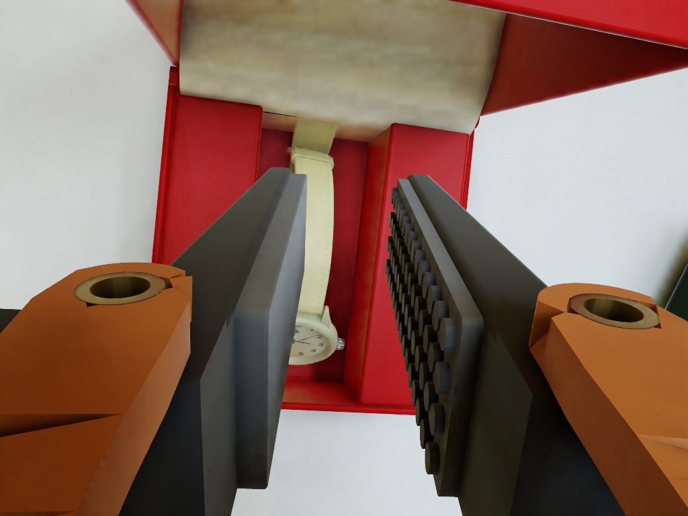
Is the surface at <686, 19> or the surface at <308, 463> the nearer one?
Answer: surface at <686, 19>
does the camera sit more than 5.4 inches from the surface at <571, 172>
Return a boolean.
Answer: true
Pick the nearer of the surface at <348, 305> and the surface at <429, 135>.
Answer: surface at <429, 135>
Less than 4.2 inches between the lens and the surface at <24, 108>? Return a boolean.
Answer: false
